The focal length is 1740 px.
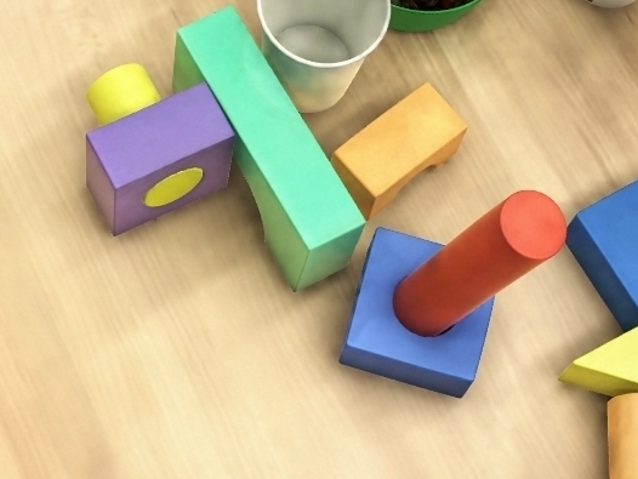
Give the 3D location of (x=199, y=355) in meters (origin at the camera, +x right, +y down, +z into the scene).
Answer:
(-0.069, 0.067, 1.000)

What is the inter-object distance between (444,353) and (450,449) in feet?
0.198

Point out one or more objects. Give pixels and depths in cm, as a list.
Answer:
- blue block (372,314): 98.2 cm
- red cylinder block (486,264): 88.6 cm
- purple block (199,140): 96.4 cm
- orange cylinder block (630,449): 97.6 cm
- long green block (301,193): 96.1 cm

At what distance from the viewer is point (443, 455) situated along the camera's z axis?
99.7 centimetres

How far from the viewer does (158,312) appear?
1006 millimetres

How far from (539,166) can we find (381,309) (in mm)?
156

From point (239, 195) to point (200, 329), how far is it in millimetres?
87

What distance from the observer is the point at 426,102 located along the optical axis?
3.384ft

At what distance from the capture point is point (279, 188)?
0.960 meters

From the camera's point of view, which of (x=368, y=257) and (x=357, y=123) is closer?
(x=368, y=257)

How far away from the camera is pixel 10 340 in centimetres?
98.9

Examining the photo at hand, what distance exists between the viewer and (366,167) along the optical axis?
3.317 feet

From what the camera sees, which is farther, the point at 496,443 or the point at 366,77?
the point at 366,77

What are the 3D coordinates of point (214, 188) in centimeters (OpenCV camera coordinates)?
(-6.2, -3.0, 103.0)

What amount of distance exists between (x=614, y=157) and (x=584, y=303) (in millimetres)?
100

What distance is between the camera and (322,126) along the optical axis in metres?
1.060

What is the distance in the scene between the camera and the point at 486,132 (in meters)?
1.072
